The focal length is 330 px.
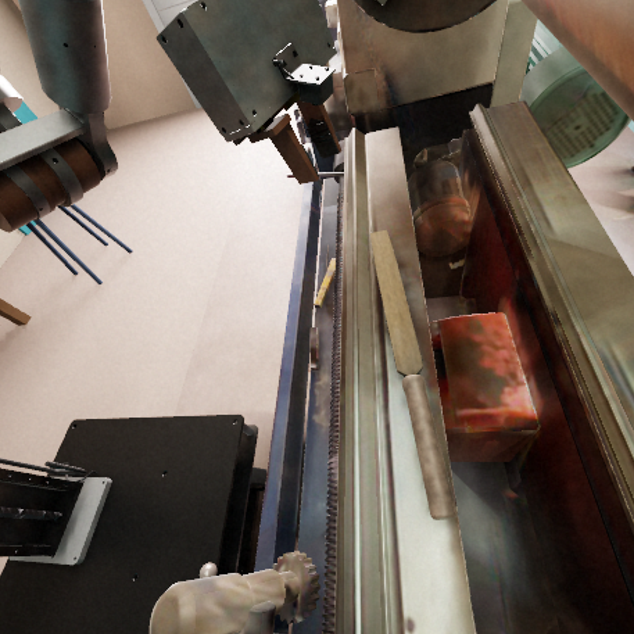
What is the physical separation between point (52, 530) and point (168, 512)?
0.24m

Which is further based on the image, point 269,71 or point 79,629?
point 79,629

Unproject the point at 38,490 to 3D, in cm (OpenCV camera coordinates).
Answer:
(-59.4, 37.2, 71.9)

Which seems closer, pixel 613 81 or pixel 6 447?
pixel 613 81

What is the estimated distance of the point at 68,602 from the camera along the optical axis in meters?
0.68

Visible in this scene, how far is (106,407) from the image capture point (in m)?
1.43

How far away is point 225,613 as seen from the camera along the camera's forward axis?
0.24m

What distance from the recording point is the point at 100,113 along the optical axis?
14.45 inches

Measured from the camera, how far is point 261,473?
3.119 ft

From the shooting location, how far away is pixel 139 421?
0.89 meters

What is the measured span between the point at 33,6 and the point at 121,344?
5.175ft

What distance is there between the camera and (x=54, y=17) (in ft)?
0.89

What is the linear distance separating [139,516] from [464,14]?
103.5cm

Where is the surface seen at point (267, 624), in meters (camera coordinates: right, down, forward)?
(-0.038, 0.237, 0.251)

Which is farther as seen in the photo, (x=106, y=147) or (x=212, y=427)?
(x=212, y=427)

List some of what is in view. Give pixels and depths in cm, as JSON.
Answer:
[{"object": "flat hand file", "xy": [425, 440], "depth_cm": 24.5}]

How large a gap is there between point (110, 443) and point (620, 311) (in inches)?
41.22

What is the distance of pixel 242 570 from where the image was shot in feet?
3.10
